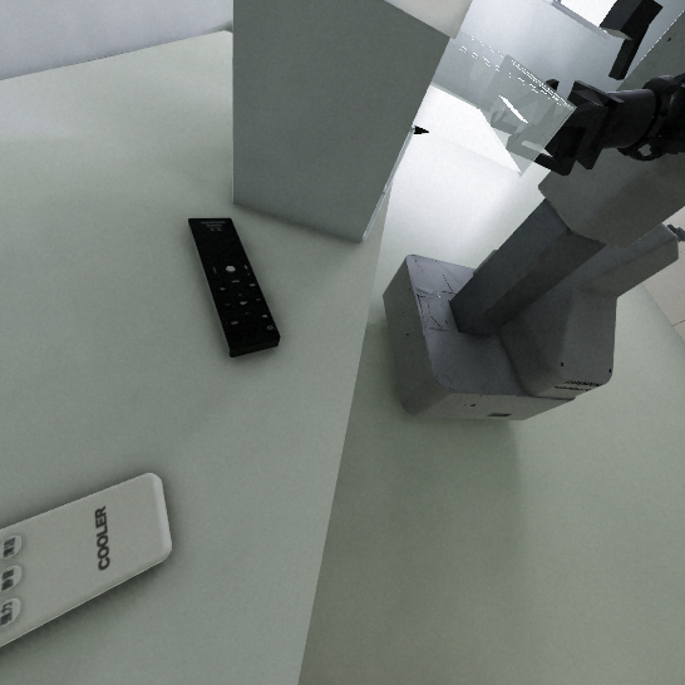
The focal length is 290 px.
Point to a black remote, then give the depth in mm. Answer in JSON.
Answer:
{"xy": [237, 310], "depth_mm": 241}

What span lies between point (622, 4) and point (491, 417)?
88.4cm

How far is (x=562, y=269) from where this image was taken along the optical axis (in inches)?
23.75

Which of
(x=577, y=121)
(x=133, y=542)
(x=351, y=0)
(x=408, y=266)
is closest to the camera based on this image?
(x=133, y=542)

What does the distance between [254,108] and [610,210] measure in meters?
0.59

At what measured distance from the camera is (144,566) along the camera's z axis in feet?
0.50

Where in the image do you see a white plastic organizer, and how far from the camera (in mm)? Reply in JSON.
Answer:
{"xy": [331, 111], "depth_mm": 242}

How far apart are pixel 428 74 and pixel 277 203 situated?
0.19 metres

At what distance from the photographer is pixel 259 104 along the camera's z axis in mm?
244

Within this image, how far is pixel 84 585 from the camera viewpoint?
0.14m

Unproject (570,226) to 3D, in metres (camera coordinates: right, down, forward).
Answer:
(0.436, -0.225, 0.500)

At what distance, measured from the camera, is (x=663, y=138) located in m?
0.30

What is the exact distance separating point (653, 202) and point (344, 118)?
0.57 metres

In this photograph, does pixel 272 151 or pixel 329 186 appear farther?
pixel 329 186

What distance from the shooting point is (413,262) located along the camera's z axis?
3.022 ft

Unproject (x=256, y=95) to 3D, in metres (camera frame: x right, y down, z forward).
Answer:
(-0.073, -0.217, 0.239)

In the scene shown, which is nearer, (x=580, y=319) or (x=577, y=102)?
(x=577, y=102)

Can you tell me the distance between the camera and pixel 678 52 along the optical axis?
14.08 inches

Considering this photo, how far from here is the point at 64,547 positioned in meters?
0.15
